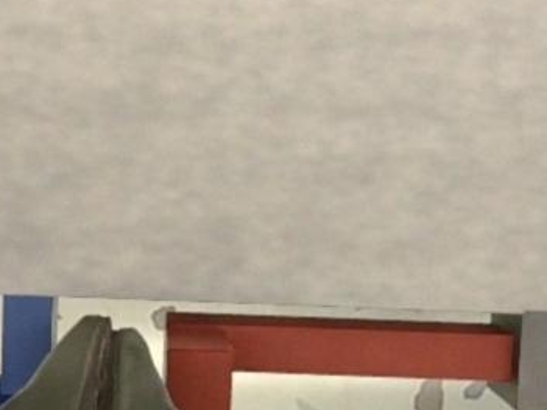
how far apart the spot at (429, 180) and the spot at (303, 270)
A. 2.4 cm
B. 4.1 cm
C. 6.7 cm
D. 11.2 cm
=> A. 2.4 cm
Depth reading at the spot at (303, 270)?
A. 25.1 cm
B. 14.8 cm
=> B. 14.8 cm
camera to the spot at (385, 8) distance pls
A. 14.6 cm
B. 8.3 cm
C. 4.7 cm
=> A. 14.6 cm
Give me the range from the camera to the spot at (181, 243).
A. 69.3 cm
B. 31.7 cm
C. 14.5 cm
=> C. 14.5 cm
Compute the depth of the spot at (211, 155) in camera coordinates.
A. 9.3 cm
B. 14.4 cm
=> B. 14.4 cm
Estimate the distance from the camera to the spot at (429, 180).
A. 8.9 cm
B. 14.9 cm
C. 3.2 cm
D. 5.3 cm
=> B. 14.9 cm
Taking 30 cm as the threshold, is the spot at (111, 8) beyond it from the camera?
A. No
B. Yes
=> A. No
